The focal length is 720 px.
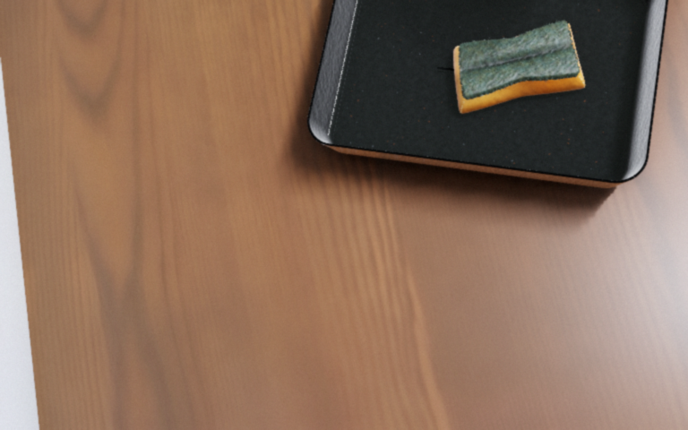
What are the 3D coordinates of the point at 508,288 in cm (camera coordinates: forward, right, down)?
(57.4, 13.1, 5.8)

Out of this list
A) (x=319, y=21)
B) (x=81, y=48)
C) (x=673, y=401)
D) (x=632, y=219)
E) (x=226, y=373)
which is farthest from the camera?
(x=81, y=48)

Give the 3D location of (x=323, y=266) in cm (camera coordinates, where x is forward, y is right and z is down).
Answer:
(61.0, -1.7, 4.4)

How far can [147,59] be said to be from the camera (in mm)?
696

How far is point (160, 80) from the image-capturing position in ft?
2.255

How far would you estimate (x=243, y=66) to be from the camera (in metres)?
0.672

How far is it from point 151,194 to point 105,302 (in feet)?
0.344

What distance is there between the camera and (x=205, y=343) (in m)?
0.617

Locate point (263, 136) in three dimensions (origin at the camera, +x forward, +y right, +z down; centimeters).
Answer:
(65.0, -7.2, -7.1)

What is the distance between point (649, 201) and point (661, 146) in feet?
0.151

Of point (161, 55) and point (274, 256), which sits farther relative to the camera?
point (161, 55)

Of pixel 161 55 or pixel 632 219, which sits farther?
pixel 161 55

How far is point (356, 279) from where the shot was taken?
602 millimetres

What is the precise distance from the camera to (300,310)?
606 millimetres

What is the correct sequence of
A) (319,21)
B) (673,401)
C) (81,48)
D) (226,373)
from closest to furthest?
(673,401)
(226,373)
(319,21)
(81,48)

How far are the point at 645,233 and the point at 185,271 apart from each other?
0.383 m

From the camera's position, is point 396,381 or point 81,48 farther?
point 81,48

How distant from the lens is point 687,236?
0.554 meters

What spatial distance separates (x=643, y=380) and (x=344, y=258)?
249mm

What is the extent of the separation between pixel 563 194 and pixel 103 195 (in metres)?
0.411

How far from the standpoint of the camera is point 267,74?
0.664m

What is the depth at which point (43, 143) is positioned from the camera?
0.699 m

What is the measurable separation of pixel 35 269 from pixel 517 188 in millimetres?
440
